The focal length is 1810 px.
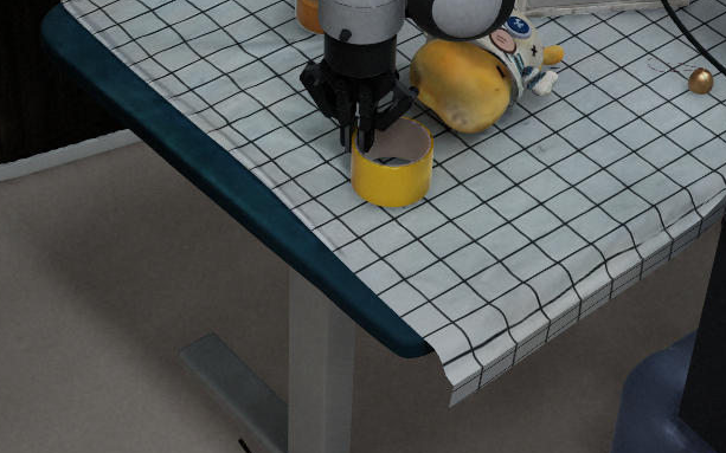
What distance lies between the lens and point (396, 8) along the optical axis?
1800mm

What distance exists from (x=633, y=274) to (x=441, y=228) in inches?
8.46

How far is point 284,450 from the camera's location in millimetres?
2563

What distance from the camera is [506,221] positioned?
1.94m

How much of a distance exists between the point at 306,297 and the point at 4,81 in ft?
2.69

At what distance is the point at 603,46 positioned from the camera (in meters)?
2.16

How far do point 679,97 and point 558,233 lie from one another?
28.2cm

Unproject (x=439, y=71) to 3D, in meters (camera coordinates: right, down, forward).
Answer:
(0.085, -0.171, 2.002)

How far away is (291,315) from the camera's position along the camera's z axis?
235.4 centimetres

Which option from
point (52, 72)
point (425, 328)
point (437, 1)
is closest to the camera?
point (437, 1)

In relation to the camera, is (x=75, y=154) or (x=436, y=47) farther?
(x=75, y=154)

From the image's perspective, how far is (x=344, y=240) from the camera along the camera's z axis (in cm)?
190.6

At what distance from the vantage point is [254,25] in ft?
7.12

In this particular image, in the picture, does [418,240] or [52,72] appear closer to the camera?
[418,240]

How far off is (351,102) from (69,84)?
1.12 metres

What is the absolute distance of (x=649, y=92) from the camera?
2103 millimetres

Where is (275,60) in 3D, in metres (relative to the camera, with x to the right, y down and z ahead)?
(-0.103, -0.194, 2.123)
